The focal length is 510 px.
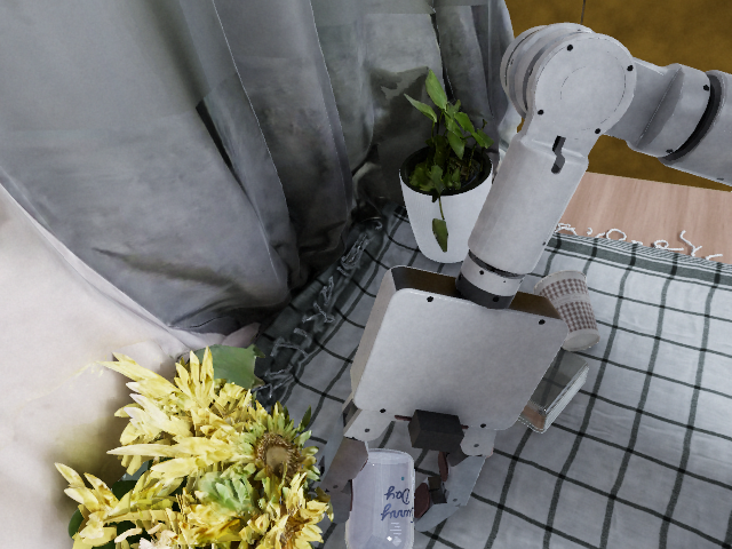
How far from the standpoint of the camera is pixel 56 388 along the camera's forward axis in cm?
45.1

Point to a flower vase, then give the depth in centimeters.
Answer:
(197,459), 39.7 centimeters

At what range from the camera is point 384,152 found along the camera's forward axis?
91.1 cm

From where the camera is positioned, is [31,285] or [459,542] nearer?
[31,285]

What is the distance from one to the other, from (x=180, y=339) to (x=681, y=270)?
2.392 ft

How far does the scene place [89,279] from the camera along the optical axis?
0.51 meters

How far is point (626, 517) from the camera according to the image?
550mm

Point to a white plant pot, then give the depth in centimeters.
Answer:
(445, 212), 75.4 centimeters

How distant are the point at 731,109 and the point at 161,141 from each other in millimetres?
452

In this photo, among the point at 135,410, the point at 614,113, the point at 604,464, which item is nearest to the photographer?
the point at 614,113

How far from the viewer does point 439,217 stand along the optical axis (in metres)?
0.77

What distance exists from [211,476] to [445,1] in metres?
0.69

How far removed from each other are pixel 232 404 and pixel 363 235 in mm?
486

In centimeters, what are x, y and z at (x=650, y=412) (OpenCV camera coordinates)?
(35.1, 17.0, 62.6)

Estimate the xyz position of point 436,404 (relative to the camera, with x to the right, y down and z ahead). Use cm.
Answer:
(6.1, 11.3, 44.1)

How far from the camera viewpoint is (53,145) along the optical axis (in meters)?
0.44

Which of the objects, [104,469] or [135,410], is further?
[104,469]

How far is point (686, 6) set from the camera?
1.01m

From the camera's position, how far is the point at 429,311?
0.39 metres
